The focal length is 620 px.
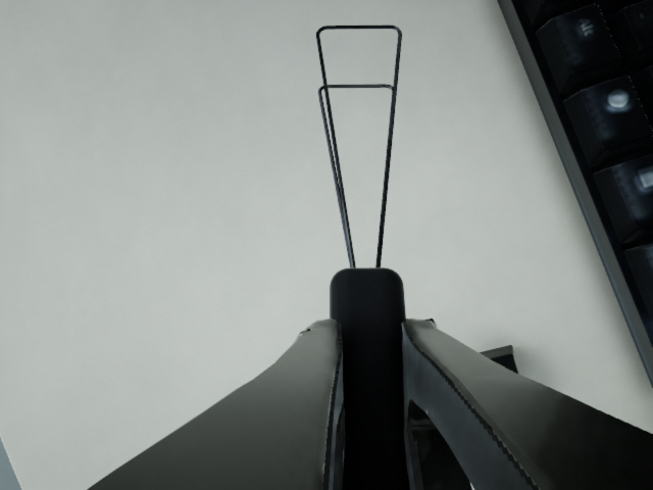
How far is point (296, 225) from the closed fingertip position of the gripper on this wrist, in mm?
115

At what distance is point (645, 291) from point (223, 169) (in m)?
0.140

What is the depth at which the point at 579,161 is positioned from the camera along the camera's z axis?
0.185 m

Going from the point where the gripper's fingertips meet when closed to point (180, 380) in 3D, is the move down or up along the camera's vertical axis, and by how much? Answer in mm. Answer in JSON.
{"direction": "down", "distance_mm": 28}

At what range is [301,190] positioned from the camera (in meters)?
0.215

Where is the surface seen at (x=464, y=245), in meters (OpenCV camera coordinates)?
(0.045, 0.000, 0.201)

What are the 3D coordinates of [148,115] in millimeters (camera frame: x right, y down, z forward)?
(-66, -48, 230)

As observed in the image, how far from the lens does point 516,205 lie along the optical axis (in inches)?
7.91

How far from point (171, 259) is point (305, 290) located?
50 mm

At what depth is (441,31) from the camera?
21.6 centimetres

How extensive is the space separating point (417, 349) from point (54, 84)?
211 millimetres

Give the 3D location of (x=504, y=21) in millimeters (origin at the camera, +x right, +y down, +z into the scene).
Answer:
(61, -77, 213)

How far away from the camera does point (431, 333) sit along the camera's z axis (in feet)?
0.294

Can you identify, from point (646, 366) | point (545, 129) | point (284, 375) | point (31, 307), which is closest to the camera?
point (284, 375)

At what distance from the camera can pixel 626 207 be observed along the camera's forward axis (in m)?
0.171

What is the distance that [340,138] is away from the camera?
21.6 cm

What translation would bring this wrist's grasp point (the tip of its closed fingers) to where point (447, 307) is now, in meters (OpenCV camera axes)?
(0.032, 0.002, 0.097)

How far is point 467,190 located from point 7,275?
0.168 m

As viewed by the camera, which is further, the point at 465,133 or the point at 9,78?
the point at 9,78

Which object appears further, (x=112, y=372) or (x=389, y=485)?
(x=112, y=372)

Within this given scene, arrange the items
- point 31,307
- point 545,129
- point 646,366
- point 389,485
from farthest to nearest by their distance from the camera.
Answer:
point 31,307
point 545,129
point 646,366
point 389,485

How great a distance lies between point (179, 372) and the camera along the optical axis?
0.210 meters

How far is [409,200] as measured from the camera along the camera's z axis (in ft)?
0.680

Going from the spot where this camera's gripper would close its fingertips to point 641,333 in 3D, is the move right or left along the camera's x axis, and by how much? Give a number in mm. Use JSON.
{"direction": "right", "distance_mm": 83}

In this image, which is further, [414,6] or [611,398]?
[414,6]

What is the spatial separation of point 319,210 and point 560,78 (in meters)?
0.086

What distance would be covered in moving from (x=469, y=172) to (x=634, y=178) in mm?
51
